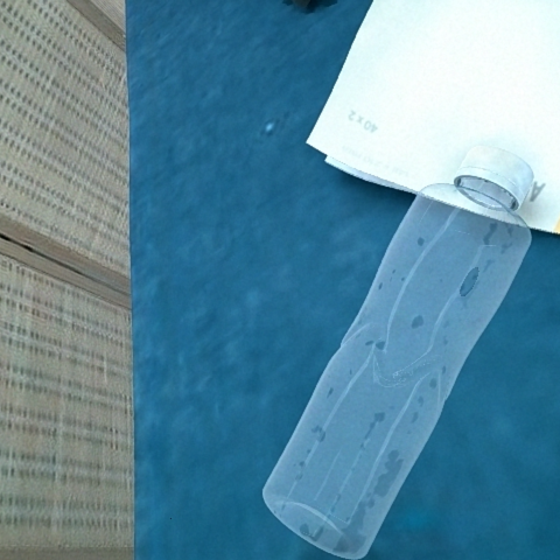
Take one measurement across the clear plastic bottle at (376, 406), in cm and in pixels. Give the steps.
True size ~ 16.7 cm
Opposite edges: (307, 541), (492, 183)
Apparent size = sqrt((492 - 307)**2 + (541 - 183)**2) = 403 px
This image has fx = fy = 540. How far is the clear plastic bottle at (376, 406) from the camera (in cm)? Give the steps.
Distance = focal length * true size / apparent size = 540 * 16.7 / 403 = 22.4 cm
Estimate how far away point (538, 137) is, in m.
0.27
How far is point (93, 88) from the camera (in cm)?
102.5
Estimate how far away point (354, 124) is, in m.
0.30
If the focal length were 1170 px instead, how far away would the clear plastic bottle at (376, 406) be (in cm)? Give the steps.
Distance = focal length * true size / apparent size = 1170 * 16.7 / 403 = 48.5 cm
